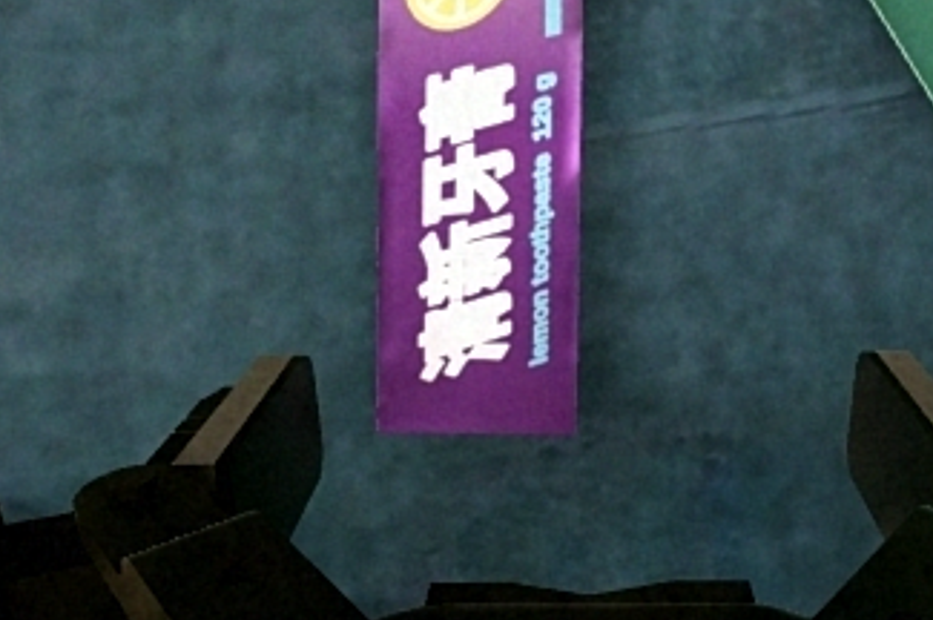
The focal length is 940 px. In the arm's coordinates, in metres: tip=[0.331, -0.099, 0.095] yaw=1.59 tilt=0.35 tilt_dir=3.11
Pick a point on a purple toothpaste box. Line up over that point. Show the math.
Purple toothpaste box: pixel (443, 96)
Spot straight below the gripper: (575, 357)
Offset right in the image ≈ -0.037 m
Offset up in the image ≈ 0.074 m
Image right, in the arm's axes = (cos(yaw), sin(yaw)) = (cos(1.59), sin(1.59)) = (-0.019, 1.000)
Image up, in the arm's axes = (-sin(yaw), cos(yaw)) = (-1.000, -0.019)
Move = offset right × image right + offset up × image up = -0.037 × (-0.019, 1.000) + 0.074 × (-1.000, -0.019) = (-0.073, -0.038) m
Goal = tip + move = (0.331, -0.099) + (-0.073, -0.038) = (0.258, -0.137) m
Length of the move = √((-0.073)² + (-0.038)²) = 0.082 m
Already lined up (within 0.02 m)? 0.082 ≥ 0.02, so no
